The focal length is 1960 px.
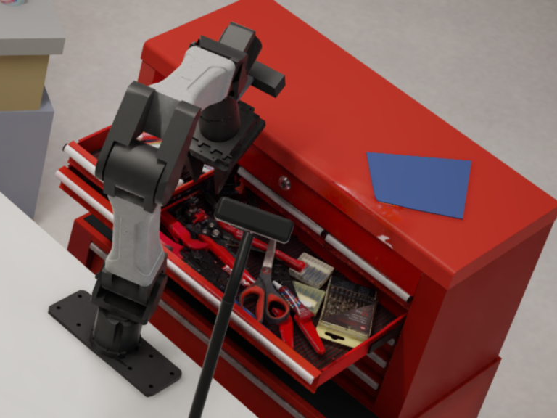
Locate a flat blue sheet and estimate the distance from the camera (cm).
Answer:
[447, 197], 276.9 cm

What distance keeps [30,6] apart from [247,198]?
1118mm

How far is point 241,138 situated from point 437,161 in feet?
1.049

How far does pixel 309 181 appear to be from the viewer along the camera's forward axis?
2.770 meters

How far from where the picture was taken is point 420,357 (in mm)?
2752

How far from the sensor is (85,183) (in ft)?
9.234

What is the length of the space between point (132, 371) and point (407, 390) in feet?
1.411

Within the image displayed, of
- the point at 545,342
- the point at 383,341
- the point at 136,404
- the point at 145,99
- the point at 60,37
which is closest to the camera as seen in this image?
the point at 145,99

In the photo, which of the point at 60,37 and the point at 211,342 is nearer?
the point at 211,342

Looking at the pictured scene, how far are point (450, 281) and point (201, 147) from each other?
38.3 centimetres

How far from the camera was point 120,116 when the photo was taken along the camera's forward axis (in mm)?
2329

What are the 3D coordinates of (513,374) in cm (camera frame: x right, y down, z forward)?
(49.4, 34.9, 413.2)

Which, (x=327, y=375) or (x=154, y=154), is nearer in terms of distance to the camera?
(x=154, y=154)

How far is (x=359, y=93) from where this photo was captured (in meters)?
2.918

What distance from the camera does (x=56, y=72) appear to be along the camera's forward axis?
4.574m

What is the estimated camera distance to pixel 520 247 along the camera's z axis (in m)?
2.798

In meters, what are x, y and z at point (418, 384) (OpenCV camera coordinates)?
(0.201, 0.252, 2.812)

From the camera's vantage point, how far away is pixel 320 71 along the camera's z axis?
115.67 inches
